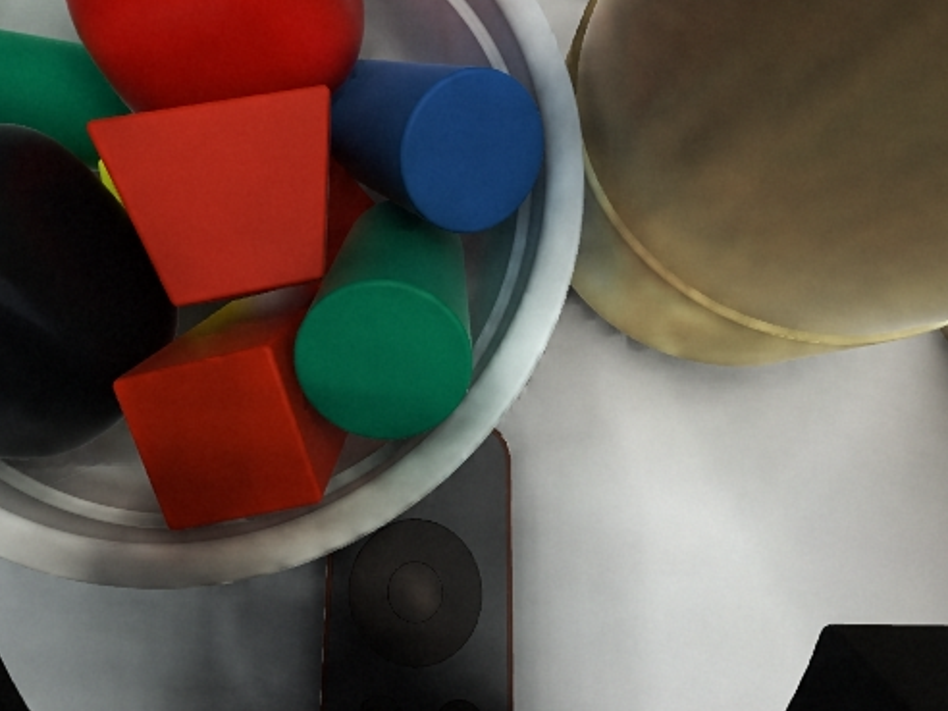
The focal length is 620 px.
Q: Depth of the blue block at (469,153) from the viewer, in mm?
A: roughly 108mm
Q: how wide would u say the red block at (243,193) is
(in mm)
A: roughly 33mm
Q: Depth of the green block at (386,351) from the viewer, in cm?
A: roughly 9.7cm
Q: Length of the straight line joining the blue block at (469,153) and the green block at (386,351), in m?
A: roughly 0.038m
